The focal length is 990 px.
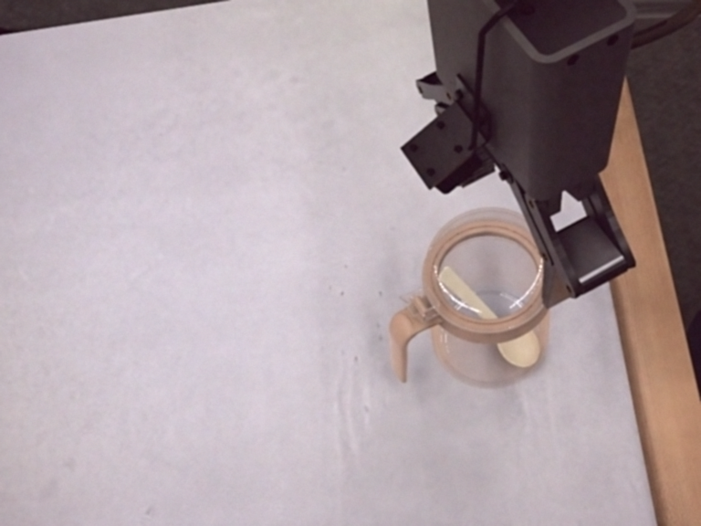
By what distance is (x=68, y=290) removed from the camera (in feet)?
2.469

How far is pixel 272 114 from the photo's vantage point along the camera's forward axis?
810 mm

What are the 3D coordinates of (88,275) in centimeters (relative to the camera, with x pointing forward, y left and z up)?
(75.7, 20.0, -0.9)

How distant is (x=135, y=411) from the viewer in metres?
0.696

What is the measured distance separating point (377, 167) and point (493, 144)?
0.326 metres

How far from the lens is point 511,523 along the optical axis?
62.2 cm

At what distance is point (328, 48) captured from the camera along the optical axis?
0.836 meters

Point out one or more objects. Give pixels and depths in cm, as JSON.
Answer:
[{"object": "clear jar", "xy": [480, 314], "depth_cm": 57.6}]

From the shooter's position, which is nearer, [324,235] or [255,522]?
[255,522]

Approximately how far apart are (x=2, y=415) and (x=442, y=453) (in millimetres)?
315

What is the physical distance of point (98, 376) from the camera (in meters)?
0.713

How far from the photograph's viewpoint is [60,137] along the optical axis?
0.828 metres

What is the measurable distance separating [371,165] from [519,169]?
349mm

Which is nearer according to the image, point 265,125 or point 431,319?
point 431,319

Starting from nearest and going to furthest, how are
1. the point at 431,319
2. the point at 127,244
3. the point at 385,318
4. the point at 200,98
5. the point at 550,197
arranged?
the point at 550,197 < the point at 431,319 < the point at 385,318 < the point at 127,244 < the point at 200,98

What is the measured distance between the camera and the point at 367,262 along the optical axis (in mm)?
729

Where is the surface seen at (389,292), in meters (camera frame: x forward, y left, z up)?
(0.715, -0.028, -0.021)

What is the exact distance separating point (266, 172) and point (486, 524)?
0.322 meters
